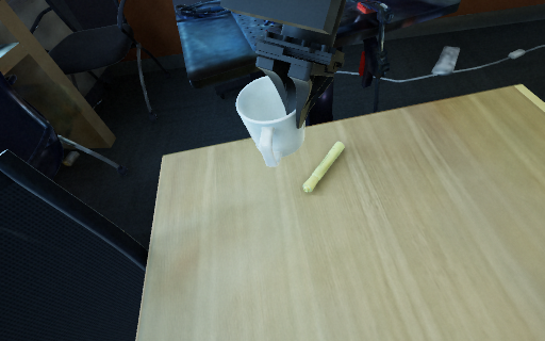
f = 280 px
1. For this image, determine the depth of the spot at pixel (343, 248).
It's roughly 41.3 centimetres from the lens.
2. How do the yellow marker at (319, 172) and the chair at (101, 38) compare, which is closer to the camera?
Looks like the yellow marker.
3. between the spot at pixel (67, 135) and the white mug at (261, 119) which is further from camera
The spot at pixel (67, 135), by depth.
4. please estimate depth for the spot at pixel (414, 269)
Around 38.3 centimetres.
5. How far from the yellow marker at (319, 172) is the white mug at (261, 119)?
Roughly 13.6 centimetres.
